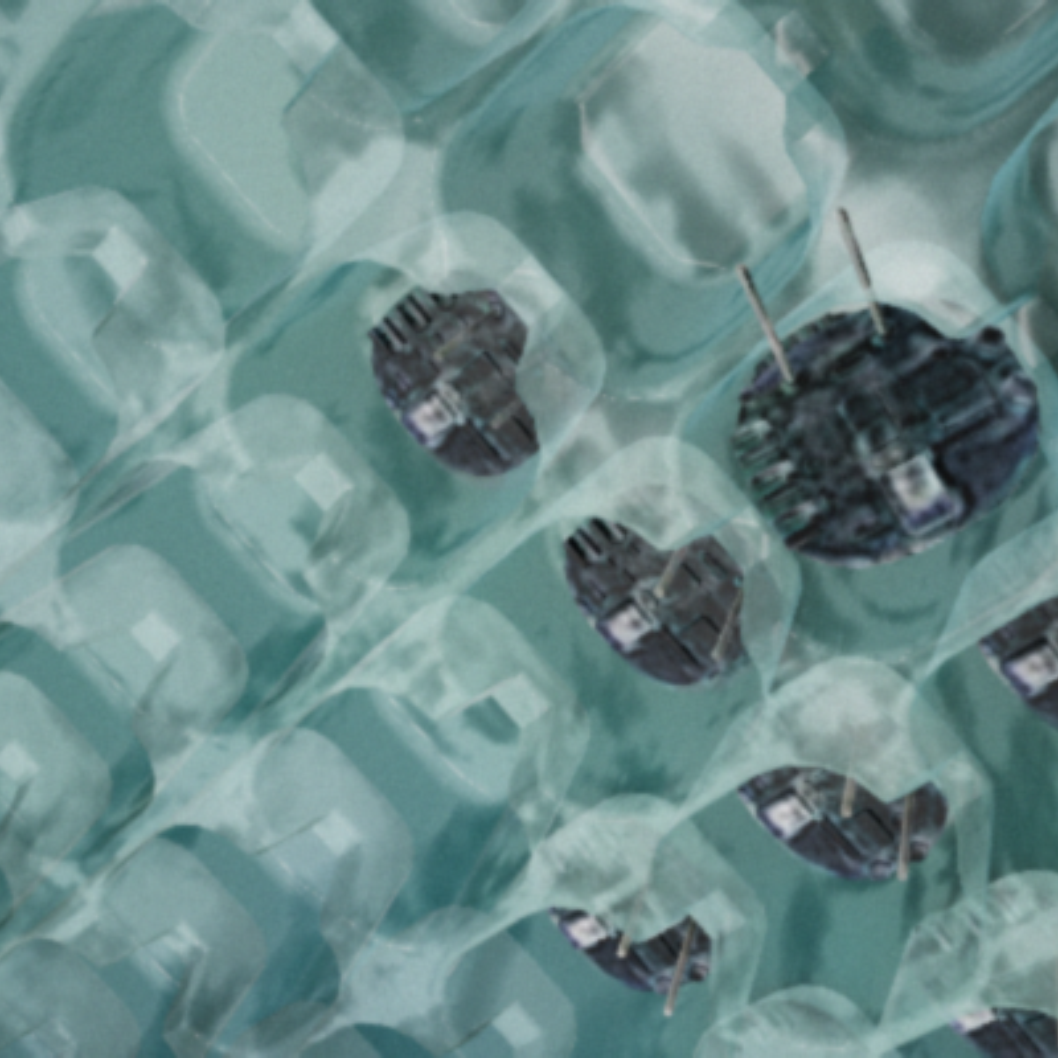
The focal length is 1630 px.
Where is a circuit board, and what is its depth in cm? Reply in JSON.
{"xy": [882, 440], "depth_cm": 13.4}
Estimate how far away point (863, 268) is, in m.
0.127
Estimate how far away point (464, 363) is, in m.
0.172
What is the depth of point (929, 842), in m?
0.175
